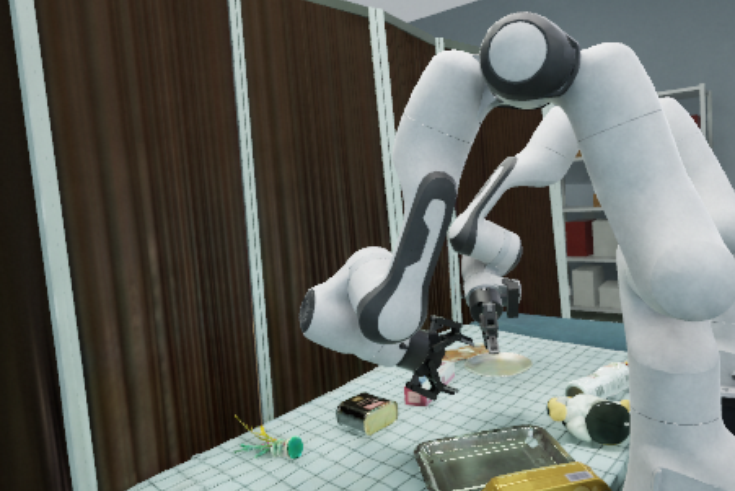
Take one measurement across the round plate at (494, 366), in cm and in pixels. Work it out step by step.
True span ≈ 13.2 cm
Edge pixels: (464, 365), (532, 365)
Span in pixels = 532 - 464 = 68 px
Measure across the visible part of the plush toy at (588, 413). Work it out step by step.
True span ≈ 8.9 cm
Edge pixels: (585, 441), (591, 395)
Span in pixels = sqrt((591 - 585)^2 + (441 - 395)^2) = 46 px
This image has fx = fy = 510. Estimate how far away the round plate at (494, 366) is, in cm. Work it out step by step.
Depth = focal length * true span / span in pixels = 510 * 13.2 / 68 = 99.0 cm
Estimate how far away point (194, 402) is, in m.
1.027
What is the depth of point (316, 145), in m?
1.340
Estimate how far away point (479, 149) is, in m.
2.092
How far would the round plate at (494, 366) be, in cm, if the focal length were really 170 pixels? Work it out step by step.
Depth = focal length * true span / span in pixels = 170 * 13.2 / 68 = 33.0 cm
